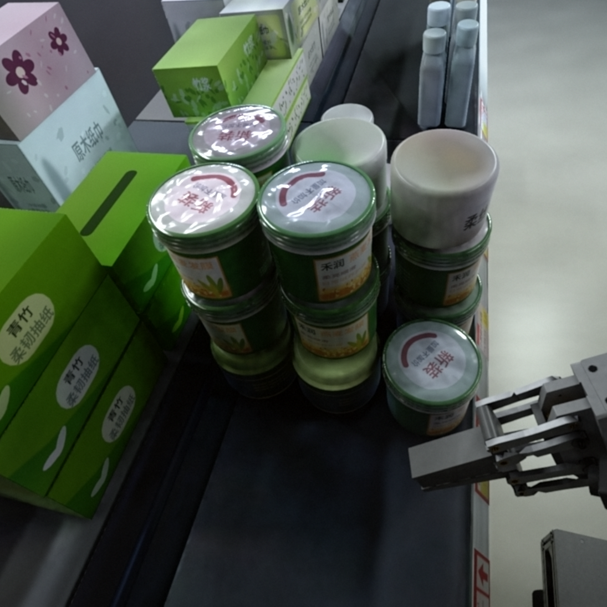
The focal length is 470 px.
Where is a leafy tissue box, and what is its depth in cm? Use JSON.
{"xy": [195, 75], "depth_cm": 71.7}
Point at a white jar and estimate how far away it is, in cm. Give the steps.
Location: (425, 227)
Endpoints: (390, 213), (484, 222)
Span in the image = sqrt((484 - 390)^2 + (222 - 213)^2) = 94 px
Actual span: about 8.7 cm
Distance = focal length * actual span / span in the image = 470 * 8.7 / 94 = 43.5 cm
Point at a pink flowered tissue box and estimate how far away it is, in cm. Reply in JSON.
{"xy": [0, 53], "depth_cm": 57.8}
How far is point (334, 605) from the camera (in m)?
0.42
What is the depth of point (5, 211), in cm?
41.7
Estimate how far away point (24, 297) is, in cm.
37.2
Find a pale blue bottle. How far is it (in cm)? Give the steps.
Location: (435, 52)
Endpoints: (427, 126), (435, 27)
Span in the image = sqrt((435 - 427)^2 + (126 - 27)^2) = 99 px
Actual span: about 17.1 cm
Distance = focal length * actual span / span in the image = 470 * 17.1 / 99 = 81.2 cm
